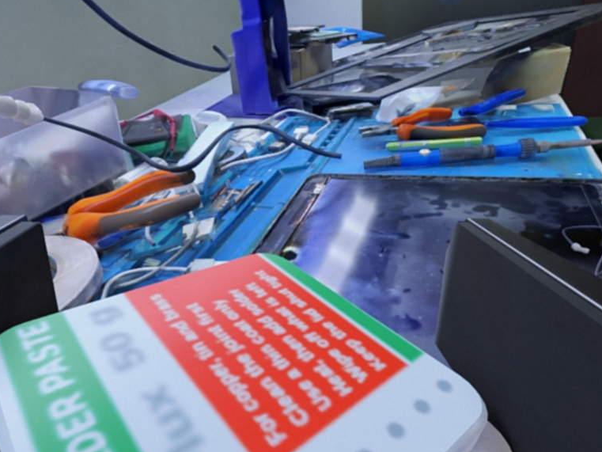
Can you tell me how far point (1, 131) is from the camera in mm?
415

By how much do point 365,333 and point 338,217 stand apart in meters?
0.243

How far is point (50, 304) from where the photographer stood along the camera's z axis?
0.228 feet

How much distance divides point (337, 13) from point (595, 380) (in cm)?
116.5

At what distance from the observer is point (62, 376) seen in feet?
0.154

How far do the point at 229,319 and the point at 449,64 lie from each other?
0.463 m

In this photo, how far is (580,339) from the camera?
45 mm

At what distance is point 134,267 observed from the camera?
28.7 centimetres

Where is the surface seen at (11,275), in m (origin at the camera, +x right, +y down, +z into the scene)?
(-0.043, 0.007, 0.058)

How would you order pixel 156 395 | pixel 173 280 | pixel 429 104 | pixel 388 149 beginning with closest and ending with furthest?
pixel 156 395
pixel 173 280
pixel 388 149
pixel 429 104

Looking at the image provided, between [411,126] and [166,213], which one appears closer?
[166,213]

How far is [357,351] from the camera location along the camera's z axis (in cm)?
6.1

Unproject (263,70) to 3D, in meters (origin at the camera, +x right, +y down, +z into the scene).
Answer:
(-0.048, -0.191, 0.523)

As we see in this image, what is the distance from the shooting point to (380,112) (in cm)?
51.1

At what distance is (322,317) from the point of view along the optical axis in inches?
2.63

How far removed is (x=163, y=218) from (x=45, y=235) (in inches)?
3.51

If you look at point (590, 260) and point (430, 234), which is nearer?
point (590, 260)

